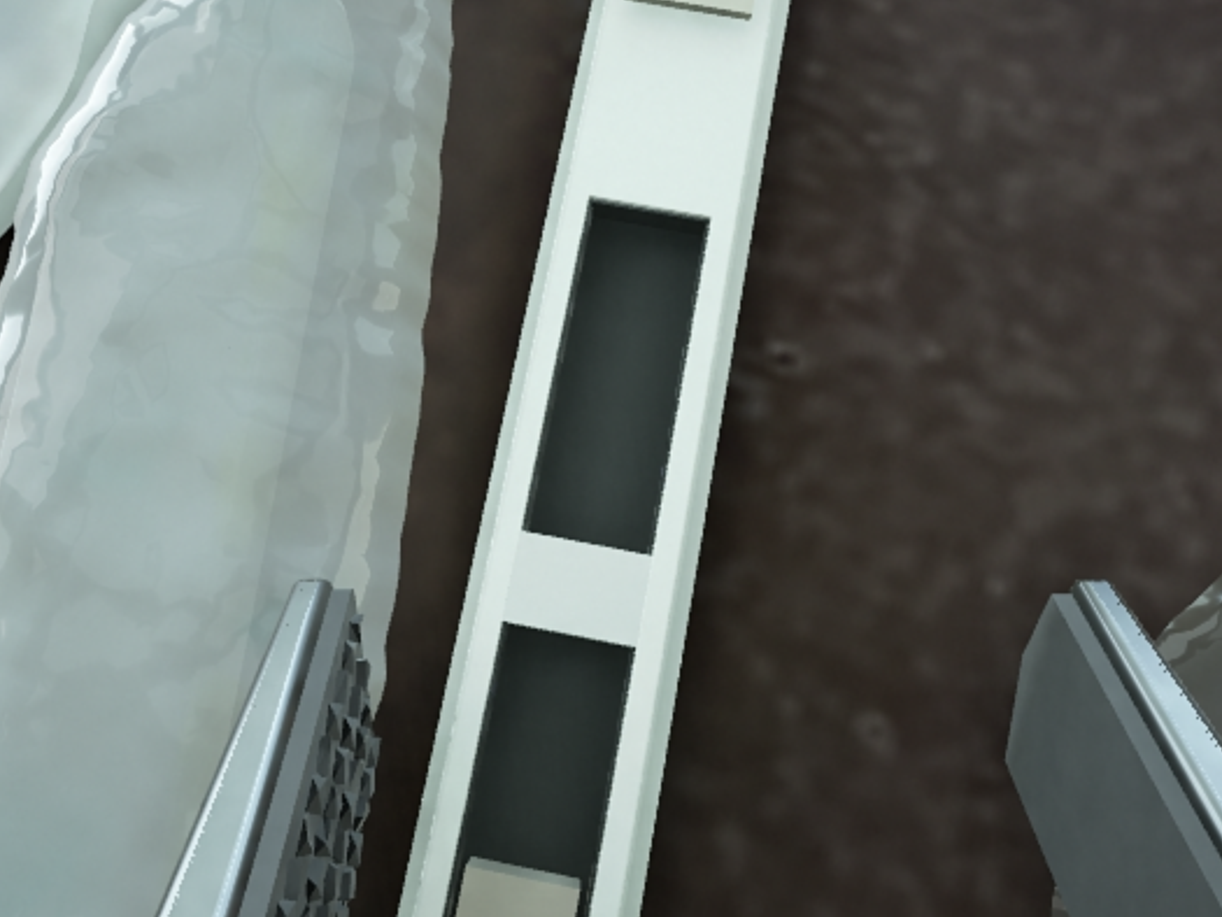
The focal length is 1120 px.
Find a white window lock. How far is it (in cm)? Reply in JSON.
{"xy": [597, 580], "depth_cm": 12.3}
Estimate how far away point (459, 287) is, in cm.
15.0
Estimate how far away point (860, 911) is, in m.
0.131
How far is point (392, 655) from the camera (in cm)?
13.9
